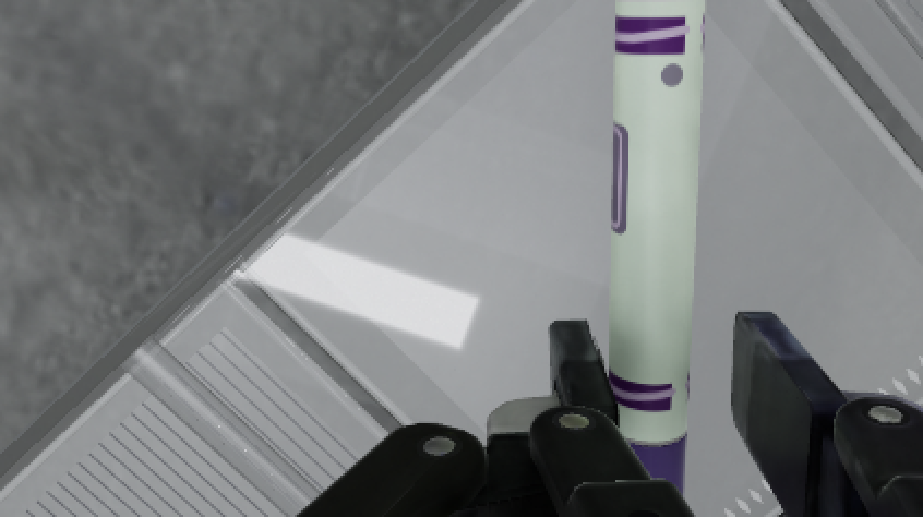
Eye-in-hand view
Measured from the camera, the point at <42, 55> is 164 millimetres away.
With the gripper as reference, the point at <36, 3> sits to the left.
The approach-axis offset between the TCP and the point at <36, 3> is 9 millimetres.
Seen from the wrist camera, the point at <42, 55> is offset from the fingertips by 113 millimetres left.
The approach depth from the fingertips to the point at <291, 83> is about 12 millimetres.
The arm's lateral step to align the jaws with the point at <291, 83> is 70 millimetres left.
